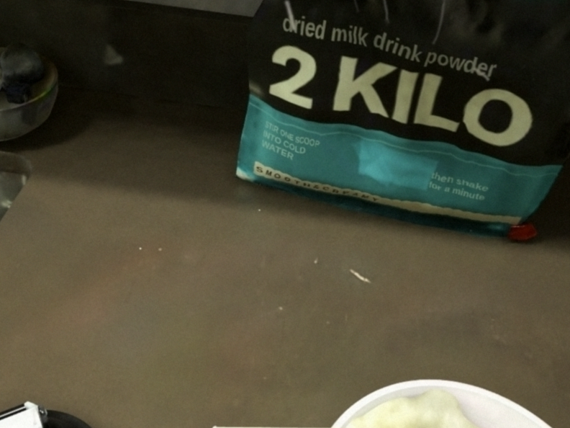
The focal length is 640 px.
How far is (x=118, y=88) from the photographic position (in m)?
0.722

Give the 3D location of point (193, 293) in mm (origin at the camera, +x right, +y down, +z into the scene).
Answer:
(-73, 64, 515)

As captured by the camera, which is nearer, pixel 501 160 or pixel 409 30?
pixel 409 30

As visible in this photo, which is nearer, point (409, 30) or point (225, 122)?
point (409, 30)

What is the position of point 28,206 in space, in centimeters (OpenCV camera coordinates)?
(-22.9, -0.7, 57.3)

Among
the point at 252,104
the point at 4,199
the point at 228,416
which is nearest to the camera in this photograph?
the point at 228,416

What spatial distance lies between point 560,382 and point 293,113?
0.298m

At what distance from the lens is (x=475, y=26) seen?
0.478 meters

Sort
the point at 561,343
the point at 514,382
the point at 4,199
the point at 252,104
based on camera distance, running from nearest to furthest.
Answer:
1. the point at 514,382
2. the point at 561,343
3. the point at 252,104
4. the point at 4,199

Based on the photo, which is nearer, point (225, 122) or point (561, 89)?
point (561, 89)

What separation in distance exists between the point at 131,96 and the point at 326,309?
1.180ft

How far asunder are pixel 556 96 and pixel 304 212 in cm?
23.7

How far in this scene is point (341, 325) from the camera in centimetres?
50.6

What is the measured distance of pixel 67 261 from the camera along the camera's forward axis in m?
0.528

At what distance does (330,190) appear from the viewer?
594 millimetres

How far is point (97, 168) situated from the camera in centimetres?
62.2

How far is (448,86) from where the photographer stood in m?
0.513

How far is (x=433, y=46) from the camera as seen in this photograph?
0.493 metres

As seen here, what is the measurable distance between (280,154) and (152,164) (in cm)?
13.8

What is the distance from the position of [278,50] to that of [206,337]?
0.779ft

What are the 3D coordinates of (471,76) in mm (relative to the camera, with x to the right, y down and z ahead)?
(145, -106, 500)

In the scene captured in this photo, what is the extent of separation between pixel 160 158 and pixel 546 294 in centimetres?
38.2

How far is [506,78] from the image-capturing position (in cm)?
49.4
